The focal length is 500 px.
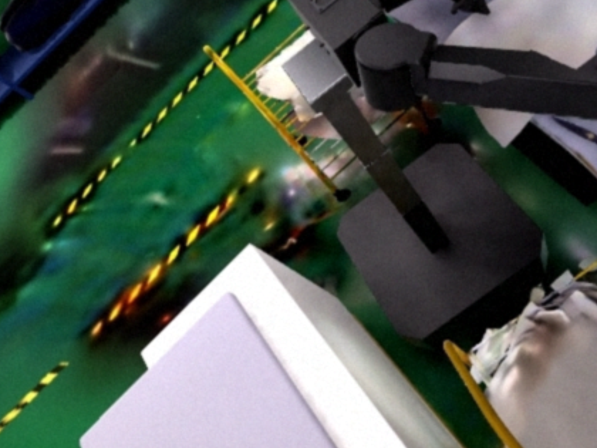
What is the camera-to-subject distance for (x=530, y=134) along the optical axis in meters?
2.00

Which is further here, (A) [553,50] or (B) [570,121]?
(A) [553,50]

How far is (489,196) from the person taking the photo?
1773mm

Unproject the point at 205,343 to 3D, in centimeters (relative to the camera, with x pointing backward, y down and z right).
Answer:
(-145.3, 33.3, -25.7)

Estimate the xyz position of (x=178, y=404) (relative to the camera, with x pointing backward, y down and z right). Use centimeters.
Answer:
(-141.8, 48.8, -32.1)

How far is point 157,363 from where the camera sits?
4.953 feet

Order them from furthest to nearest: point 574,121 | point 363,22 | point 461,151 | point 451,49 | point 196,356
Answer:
1. point 461,151
2. point 196,356
3. point 574,121
4. point 363,22
5. point 451,49

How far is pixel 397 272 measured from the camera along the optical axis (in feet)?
6.04

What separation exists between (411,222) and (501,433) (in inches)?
30.93

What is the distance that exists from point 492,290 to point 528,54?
1.05 meters

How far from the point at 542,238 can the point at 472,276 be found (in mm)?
263

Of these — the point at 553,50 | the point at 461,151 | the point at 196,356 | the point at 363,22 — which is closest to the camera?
the point at 363,22

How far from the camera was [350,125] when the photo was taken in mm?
1148

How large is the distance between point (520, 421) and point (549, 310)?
0.896ft

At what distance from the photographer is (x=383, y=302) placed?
1823 mm

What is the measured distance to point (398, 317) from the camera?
177.2cm

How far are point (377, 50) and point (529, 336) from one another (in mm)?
808

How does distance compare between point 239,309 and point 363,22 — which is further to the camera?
point 239,309

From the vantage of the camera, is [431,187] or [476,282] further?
[431,187]

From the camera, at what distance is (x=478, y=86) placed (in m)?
0.79

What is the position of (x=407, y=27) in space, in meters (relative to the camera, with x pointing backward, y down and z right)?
(-0.851, -0.340, 0.189)

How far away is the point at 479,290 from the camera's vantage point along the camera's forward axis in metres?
1.67

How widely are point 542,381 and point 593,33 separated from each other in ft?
2.90
